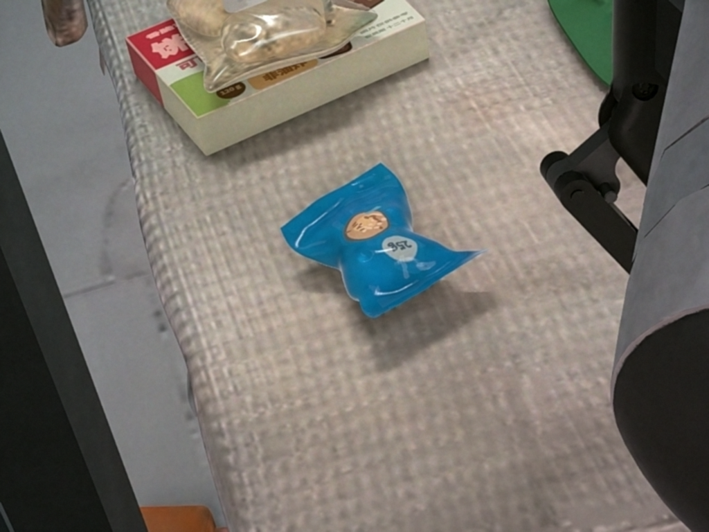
The distance between the lens and the blue snack packet at pixel (x=334, y=234) is 78.1 centimeters.
For the point at (x=658, y=331) versus the point at (x=3, y=309), closer to the camera is the point at (x=658, y=331).
In the depth comparison of the point at (x=59, y=509) and the point at (x=640, y=130), the closer one is the point at (x=640, y=130).
